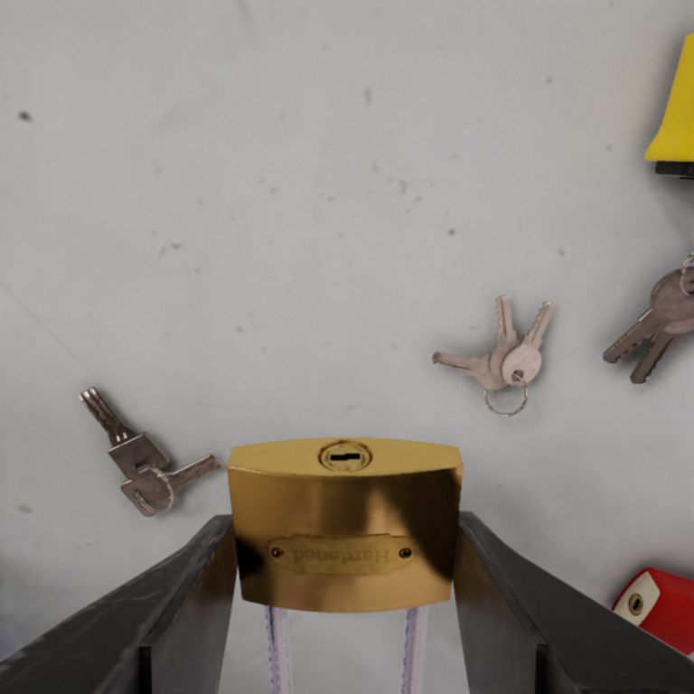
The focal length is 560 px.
> How much distance separates the camera from the brass padlock seen at (x=303, y=524)?
A) 83 mm
B) 138 mm
B) 138 mm
> How much distance separates the camera from the small silver keys seen at (x=485, y=368)?
A) 102 mm
B) 201 mm
C) 282 mm
D) 143 mm
B) 201 mm
> Okay, the spot at (x=348, y=353) versus the spot at (x=576, y=511): which one's closer to the camera?
A) the spot at (x=348, y=353)
B) the spot at (x=576, y=511)
A) the spot at (x=348, y=353)
> If you stretched a string from the brass padlock seen at (x=303, y=524) straight to the small silver keys seen at (x=485, y=368), how long would it be?
A) 94 mm
B) 168 mm
A) 94 mm
> What distance separates the spot at (x=547, y=66) from the camera?
A) 113 mm
B) 164 mm
C) 237 mm
B) 164 mm
